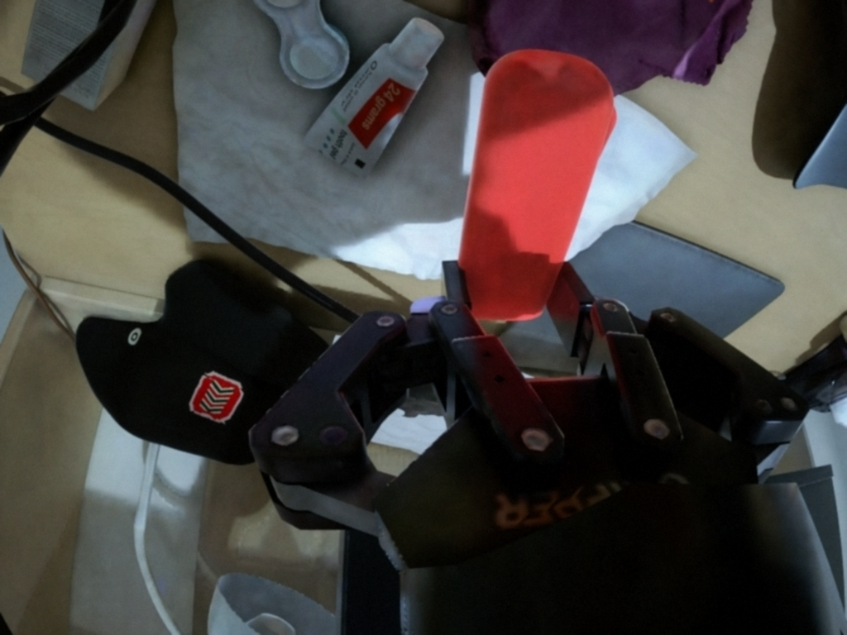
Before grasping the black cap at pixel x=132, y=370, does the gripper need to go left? yes
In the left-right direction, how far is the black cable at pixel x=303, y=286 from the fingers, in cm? Just about 8.9cm left.
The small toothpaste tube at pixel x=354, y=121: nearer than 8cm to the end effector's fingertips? no
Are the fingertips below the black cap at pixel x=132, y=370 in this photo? No.
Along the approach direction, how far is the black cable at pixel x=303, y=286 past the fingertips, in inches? 1.1in more.
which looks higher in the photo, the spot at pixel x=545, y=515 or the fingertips The fingertips are higher in the photo.
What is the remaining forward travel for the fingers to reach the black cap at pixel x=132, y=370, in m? About 0.086m along the axis.
